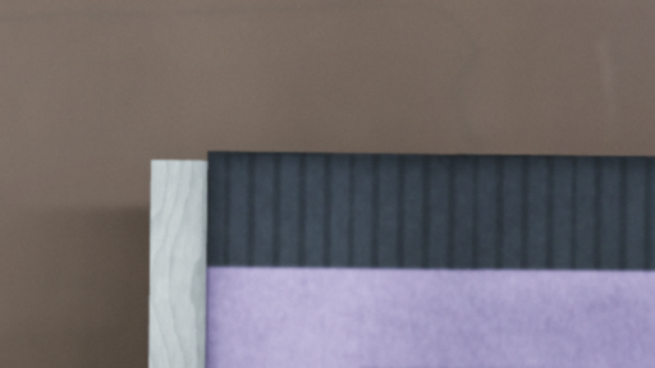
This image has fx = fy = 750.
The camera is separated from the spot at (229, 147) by 31 cm.
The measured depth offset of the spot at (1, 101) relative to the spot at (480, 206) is 9 cm.
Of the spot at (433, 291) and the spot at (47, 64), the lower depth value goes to the spot at (433, 291).
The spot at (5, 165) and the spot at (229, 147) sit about 9 cm from each other.
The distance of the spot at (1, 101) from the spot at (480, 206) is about 20 cm.
